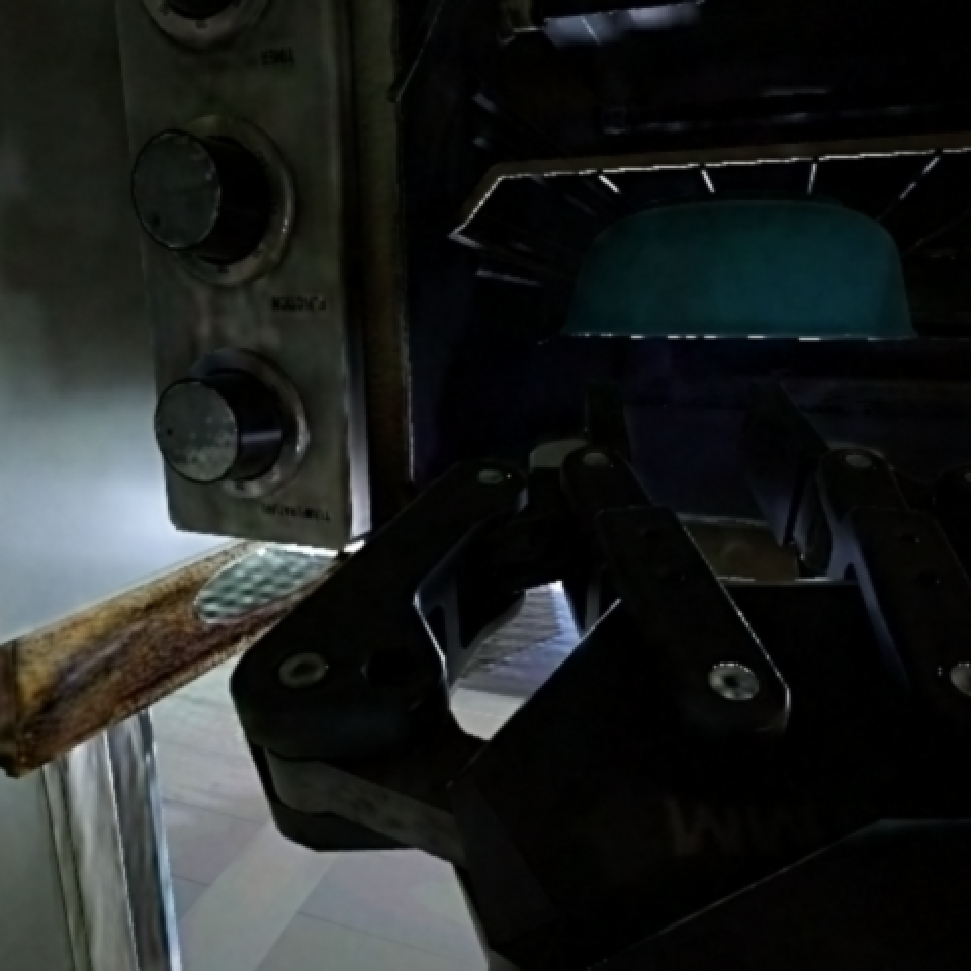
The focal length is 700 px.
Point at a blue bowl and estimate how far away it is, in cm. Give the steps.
Position in the image: (644, 255)
Opposite edges: (582, 263), (900, 263)
Size in the image = 900 - 582 = 318 px
Physical size ~ 9.3 cm
Distance from the camera = focal length * physical size / size in the image = 700 * 9.3 / 318 = 20.5 cm
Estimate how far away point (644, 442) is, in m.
0.30
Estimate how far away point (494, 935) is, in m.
0.06
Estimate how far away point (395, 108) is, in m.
0.18
